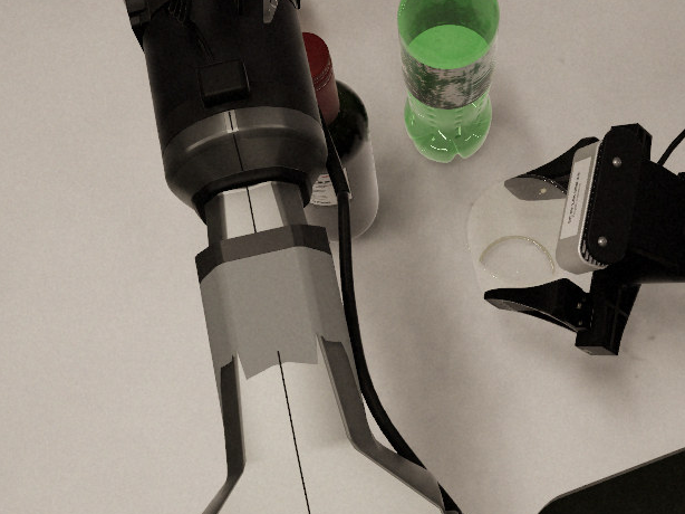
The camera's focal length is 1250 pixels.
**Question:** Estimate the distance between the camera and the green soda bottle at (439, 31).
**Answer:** approximately 74.0 cm

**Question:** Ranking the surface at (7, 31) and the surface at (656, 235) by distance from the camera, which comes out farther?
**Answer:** the surface at (7, 31)

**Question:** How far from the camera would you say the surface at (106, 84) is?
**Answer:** approximately 96.0 cm

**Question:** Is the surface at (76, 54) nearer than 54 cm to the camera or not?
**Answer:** no

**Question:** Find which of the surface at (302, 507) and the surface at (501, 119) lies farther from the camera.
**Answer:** the surface at (501, 119)

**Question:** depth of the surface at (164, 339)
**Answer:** approximately 89.3 cm

